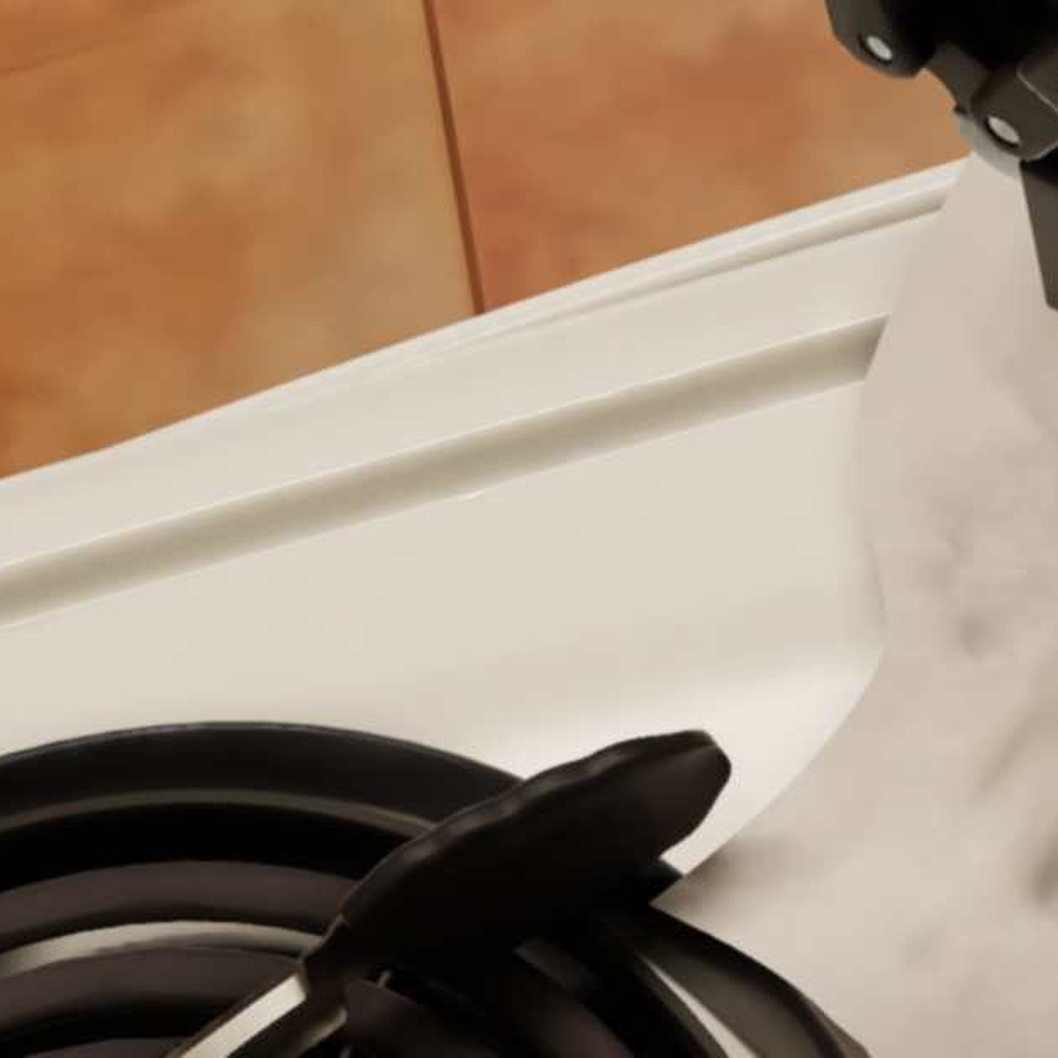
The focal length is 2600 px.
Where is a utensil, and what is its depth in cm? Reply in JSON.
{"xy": [423, 887], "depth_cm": 33.5}
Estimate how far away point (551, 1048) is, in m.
0.35
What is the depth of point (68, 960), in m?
0.37
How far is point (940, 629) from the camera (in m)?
0.37
